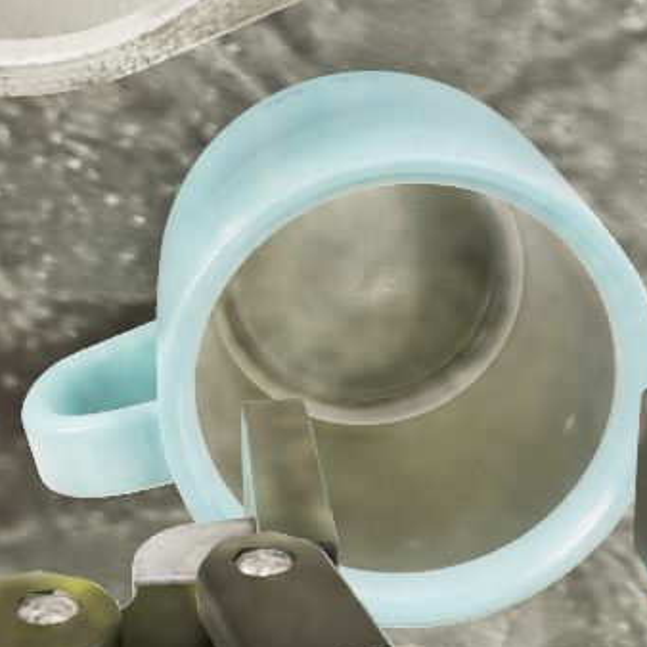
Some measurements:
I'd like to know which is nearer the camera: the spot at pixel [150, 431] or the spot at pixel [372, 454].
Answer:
The spot at pixel [150, 431].
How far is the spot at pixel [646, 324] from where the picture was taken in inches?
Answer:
Approx. 8.9 in.
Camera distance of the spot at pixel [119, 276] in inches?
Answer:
Approx. 12.1 in.
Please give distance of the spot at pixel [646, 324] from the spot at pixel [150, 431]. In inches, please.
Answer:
Approx. 3.2 in.
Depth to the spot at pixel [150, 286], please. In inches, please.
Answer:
Approx. 12.1 in.
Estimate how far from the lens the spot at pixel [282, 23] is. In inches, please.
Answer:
Approx. 11.5 in.
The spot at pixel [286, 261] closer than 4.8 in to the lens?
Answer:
No.
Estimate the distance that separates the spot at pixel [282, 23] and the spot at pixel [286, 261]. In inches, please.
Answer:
Approx. 2.0 in.
